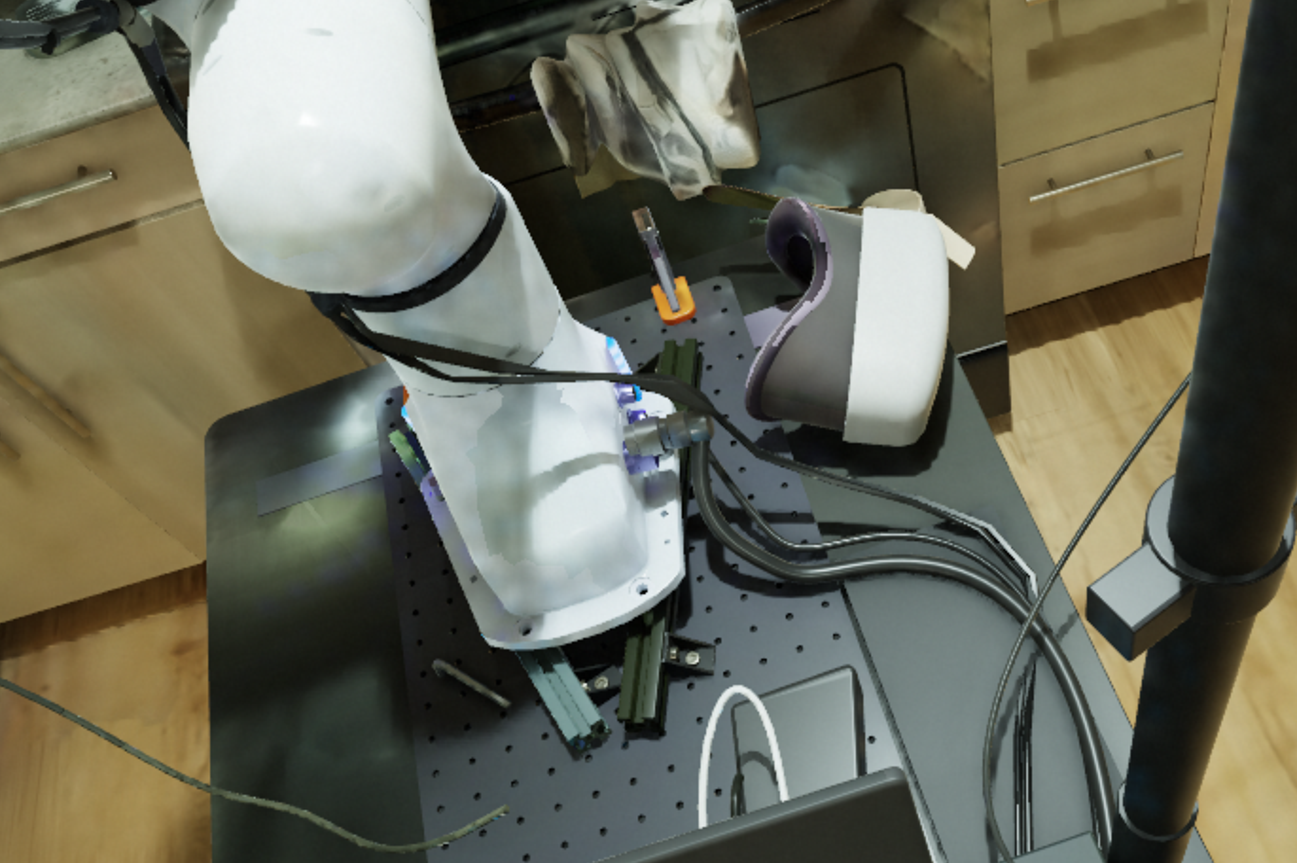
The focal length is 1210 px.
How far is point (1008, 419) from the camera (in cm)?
181.1
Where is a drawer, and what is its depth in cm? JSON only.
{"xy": [1144, 193], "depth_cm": 160.6}
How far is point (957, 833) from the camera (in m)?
0.712
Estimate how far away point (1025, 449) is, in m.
1.779
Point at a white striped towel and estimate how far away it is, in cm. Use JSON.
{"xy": [637, 91], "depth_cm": 103.5}
